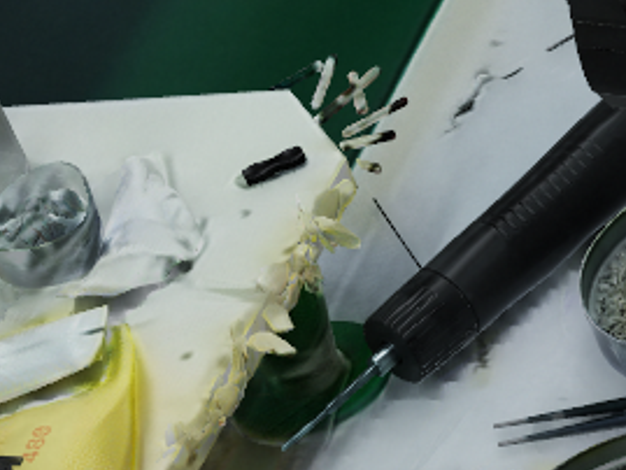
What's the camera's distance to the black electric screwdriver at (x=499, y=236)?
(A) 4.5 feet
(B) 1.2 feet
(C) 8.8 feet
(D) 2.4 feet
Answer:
A
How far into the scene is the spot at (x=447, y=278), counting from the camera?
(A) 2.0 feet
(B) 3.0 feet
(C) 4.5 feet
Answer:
C
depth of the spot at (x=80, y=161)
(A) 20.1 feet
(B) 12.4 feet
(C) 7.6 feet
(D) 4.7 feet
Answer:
D
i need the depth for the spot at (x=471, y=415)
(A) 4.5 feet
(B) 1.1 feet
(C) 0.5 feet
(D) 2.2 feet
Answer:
A
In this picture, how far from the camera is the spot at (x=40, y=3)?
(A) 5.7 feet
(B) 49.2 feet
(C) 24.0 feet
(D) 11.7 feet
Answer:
A
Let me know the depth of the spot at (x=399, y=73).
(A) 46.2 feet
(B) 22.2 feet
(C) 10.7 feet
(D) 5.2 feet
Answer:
D
